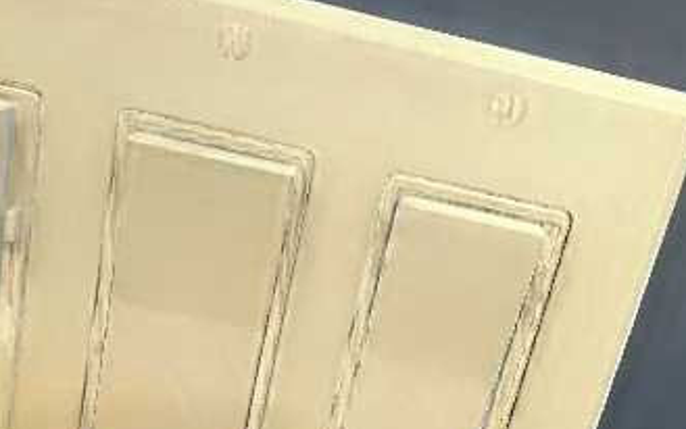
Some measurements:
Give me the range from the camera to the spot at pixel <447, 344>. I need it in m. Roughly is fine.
0.14 meters
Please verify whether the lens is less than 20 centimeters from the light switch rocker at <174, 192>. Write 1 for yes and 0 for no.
1
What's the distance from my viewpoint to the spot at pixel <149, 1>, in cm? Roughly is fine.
13 centimeters
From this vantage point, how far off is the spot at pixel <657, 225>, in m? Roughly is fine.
0.14 meters
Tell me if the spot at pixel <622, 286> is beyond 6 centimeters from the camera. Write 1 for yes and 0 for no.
1
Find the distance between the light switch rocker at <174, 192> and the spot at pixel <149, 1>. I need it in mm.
31 millimeters
